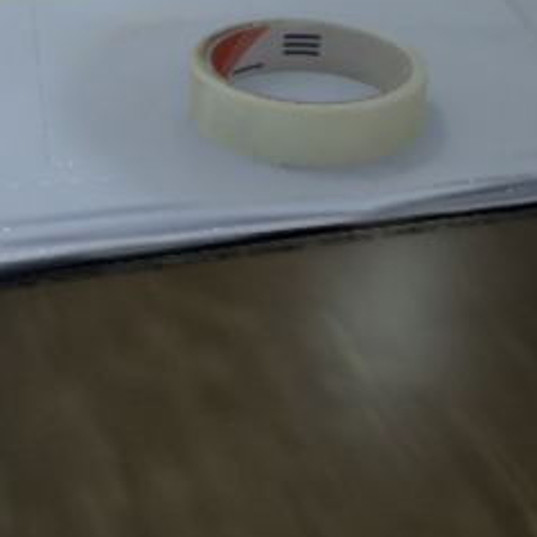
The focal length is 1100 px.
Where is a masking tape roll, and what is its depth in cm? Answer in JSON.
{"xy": [364, 48], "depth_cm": 46.5}
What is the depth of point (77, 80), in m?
0.471
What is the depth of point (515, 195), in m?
0.399
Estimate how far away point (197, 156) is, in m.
0.413
